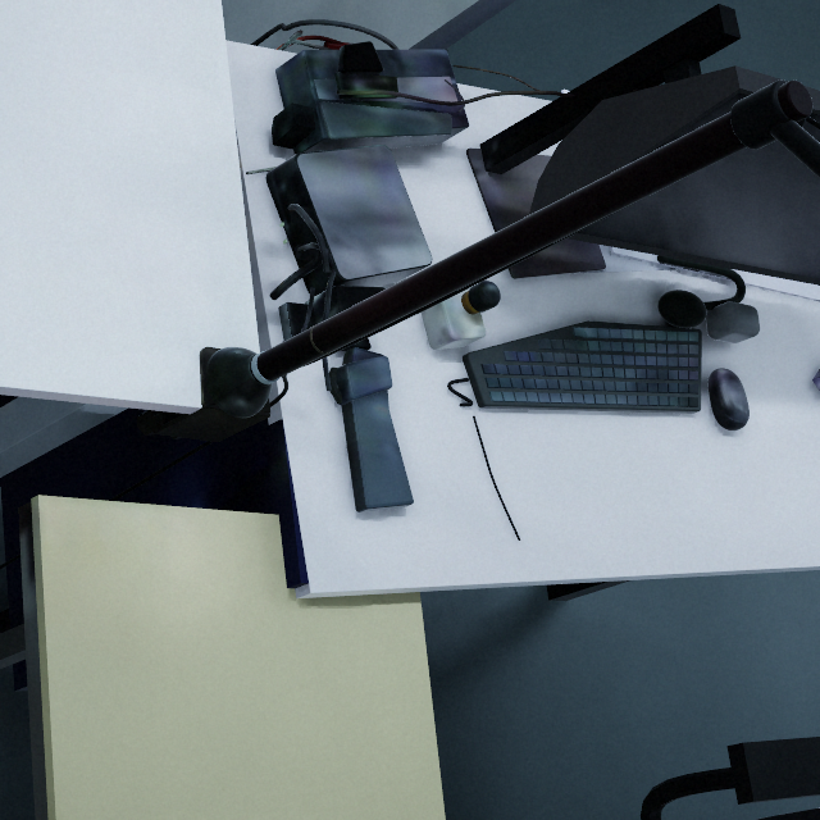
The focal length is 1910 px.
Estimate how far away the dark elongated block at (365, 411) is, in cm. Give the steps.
Real size ~ 17.4 cm
Endpoints: (354, 347), (382, 509)
Apparent size = sqrt((382 - 354)**2 + (509 - 347)**2) = 164 px
Distance = focal length * real size / apparent size = 1910 * 17.4 / 164 = 202.6 cm
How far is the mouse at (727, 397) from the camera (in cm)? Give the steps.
Real size ~ 8.2 cm
Endpoints: (720, 367), (736, 430)
Apparent size = sqrt((736 - 720)**2 + (430 - 367)**2) = 65 px
Distance = focal length * real size / apparent size = 1910 * 8.2 / 65 = 241.0 cm
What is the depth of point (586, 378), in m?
2.23
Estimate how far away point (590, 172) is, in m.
2.01
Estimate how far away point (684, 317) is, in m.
2.35
